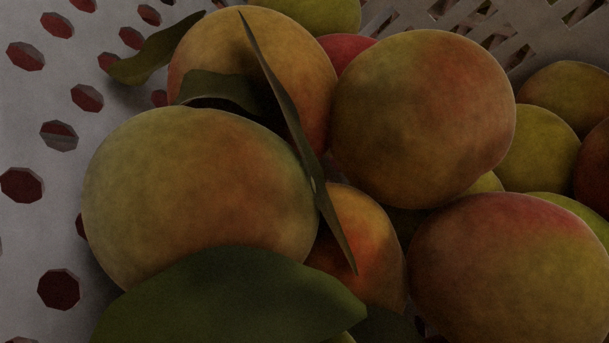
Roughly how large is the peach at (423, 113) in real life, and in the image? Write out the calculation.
Real size ≈ 5.5 cm
Endpoints: (345, 175), (494, 57)
Size in pixels = √((494 - 345)² + (175 - 57)²) = 190 px
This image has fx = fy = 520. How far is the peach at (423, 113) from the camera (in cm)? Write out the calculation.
Depth = focal length · real size / size in pixels = 520 · 5.5 / 190 = 15.1 cm
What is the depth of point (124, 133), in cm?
11.8
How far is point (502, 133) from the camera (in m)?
0.15
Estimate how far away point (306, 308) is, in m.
0.10
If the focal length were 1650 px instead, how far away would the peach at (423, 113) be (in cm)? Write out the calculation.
Depth = focal length · real size / size in pixels = 1650 · 5.5 / 190 = 47.8 cm
